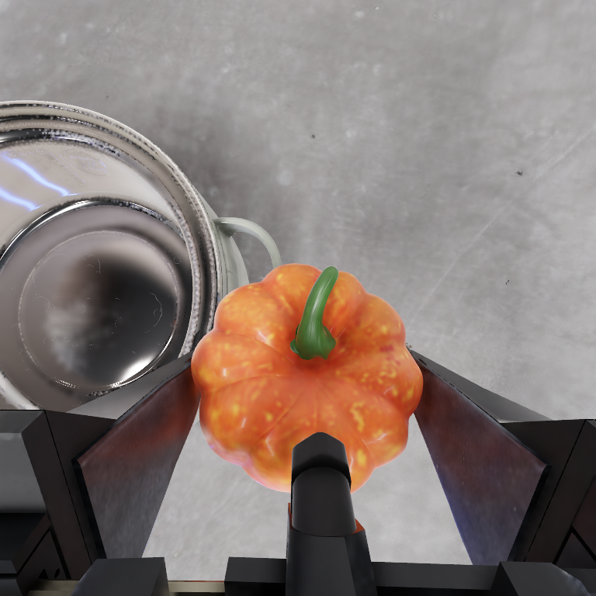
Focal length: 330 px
**camera to point (358, 402) distance pls
Roughly is fine. Tell me briefly.**
That's 10 cm.

**Distance, the orange pumpkin at (296, 318) to point (230, 121)? Roughly is fine. Tell me briefly.**
Somewhere around 32 cm.

**Point (239, 91) — depth? Roughly is fine. Tell me briefly.**
Its depth is about 35 cm.

